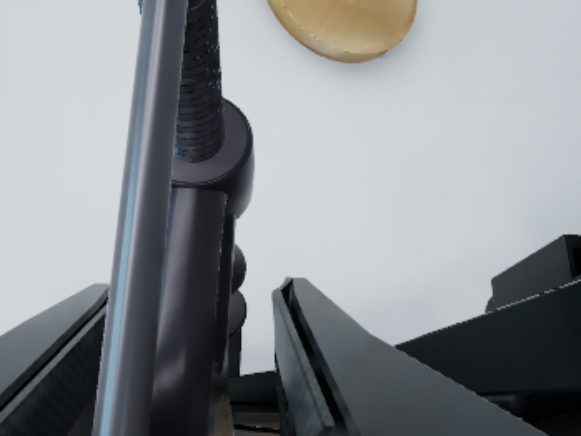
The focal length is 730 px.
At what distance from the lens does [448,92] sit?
0.41m

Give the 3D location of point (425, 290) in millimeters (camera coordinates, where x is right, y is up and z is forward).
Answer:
(68, -37, 375)

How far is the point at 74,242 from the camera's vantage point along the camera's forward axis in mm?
298

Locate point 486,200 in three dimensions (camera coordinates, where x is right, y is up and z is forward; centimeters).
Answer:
(10.7, 1.0, 40.7)

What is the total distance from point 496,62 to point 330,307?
36.9 cm

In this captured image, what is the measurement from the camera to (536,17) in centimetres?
46.0

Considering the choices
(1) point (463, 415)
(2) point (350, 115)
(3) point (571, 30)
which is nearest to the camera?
(1) point (463, 415)

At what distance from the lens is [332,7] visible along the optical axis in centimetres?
37.3

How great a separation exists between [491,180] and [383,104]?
3.04 inches

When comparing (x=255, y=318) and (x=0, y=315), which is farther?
(x=255, y=318)

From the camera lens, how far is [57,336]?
0.09 m

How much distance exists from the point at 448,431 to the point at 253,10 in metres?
0.33

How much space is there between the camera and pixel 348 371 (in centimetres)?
7.5

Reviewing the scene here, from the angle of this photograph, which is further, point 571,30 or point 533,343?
point 571,30

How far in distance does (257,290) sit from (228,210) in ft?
0.73

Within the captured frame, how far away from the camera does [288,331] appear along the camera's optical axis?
8.8 cm

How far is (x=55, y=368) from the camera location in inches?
2.97

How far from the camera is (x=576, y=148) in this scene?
0.45 metres

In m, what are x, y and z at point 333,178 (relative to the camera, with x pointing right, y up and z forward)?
(0.021, 0.019, 0.364)

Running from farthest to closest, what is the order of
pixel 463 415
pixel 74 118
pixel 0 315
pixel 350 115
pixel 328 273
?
1. pixel 350 115
2. pixel 328 273
3. pixel 74 118
4. pixel 0 315
5. pixel 463 415

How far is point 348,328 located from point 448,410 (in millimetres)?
25

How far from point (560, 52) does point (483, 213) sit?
0.431 feet

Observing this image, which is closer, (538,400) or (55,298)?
(538,400)
